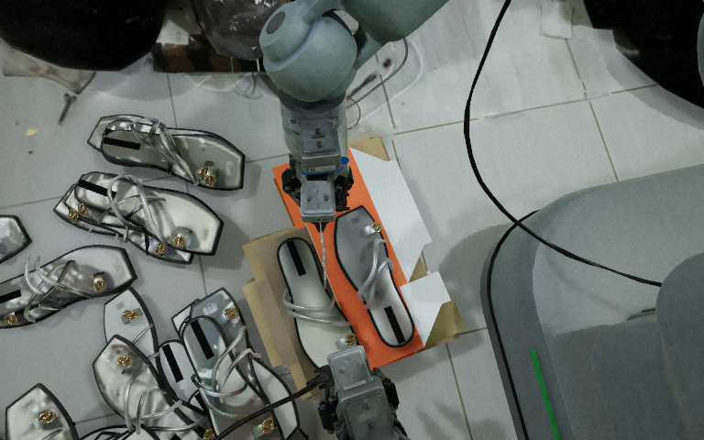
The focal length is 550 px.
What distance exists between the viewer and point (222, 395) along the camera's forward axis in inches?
32.41

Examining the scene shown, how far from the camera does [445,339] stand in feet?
3.03

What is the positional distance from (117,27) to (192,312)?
1.593ft

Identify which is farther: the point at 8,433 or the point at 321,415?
the point at 8,433

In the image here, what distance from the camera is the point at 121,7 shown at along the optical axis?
889mm

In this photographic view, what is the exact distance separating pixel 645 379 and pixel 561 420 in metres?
0.31

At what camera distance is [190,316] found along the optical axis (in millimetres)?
910

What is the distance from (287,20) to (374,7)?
84mm

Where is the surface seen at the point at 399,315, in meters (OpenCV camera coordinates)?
(0.076, 0.154, 0.885)

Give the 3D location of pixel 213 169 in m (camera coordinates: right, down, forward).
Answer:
(-0.244, -0.089, 0.966)

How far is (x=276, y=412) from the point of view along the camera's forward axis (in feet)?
2.90

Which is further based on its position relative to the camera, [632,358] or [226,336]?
[226,336]

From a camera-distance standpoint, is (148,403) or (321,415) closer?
(321,415)

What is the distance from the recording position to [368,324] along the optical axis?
903 millimetres

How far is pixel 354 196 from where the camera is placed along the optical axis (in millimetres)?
952

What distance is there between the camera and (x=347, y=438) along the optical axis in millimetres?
543

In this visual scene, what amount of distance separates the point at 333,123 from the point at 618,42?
2.556 feet
